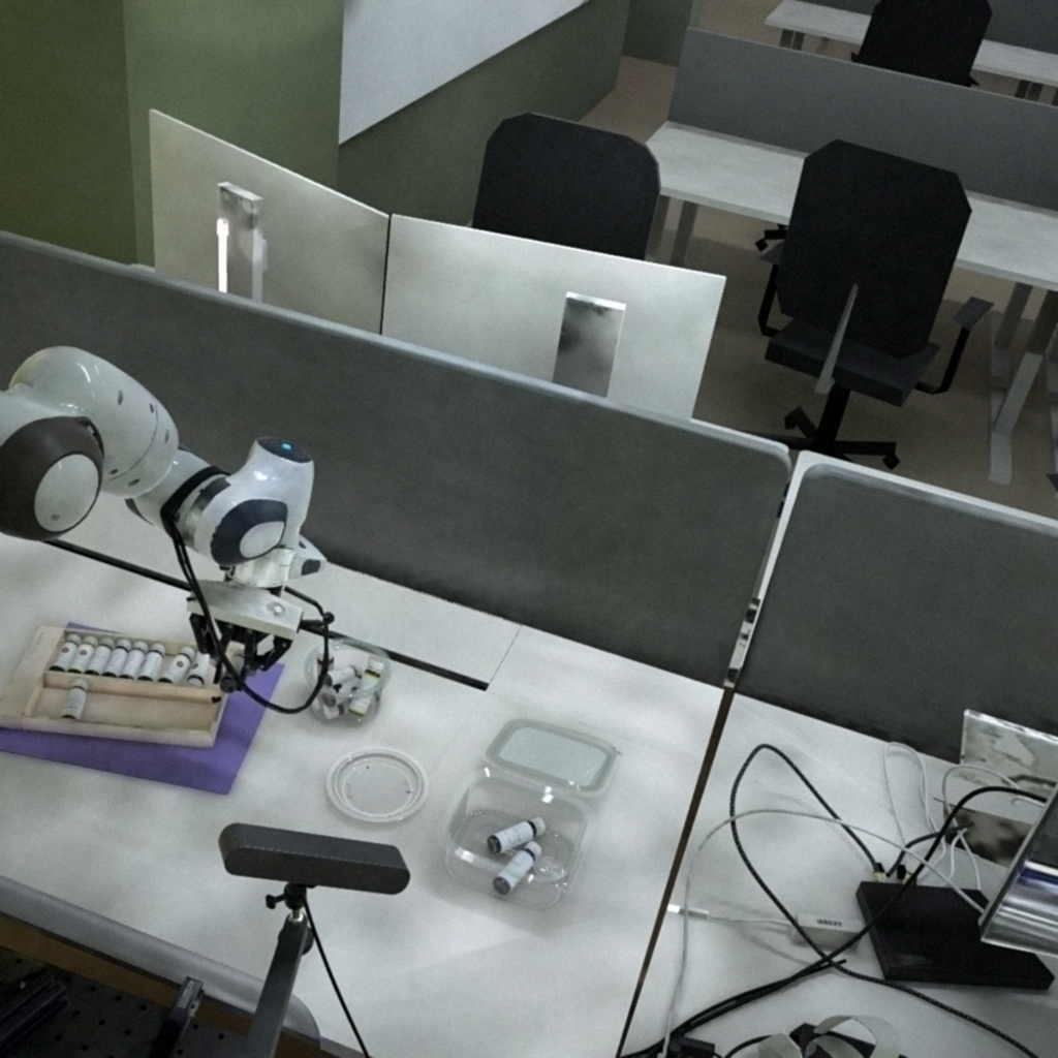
Question: how wide would u say the round plastic lid @ (379,794) is
Measure in m. Tell me briefly.
Answer: 0.13 m wide.

Question: Please report the distance between the lens and the purple sheet @ (209,768). Measure in m. Tell me briefly.
Answer: 1.57 m or so.

Question: What distance is the round plastic lid @ (379,794) from the camera at? Measure in m. Tell me briefly.
Answer: 1.57 m or so.

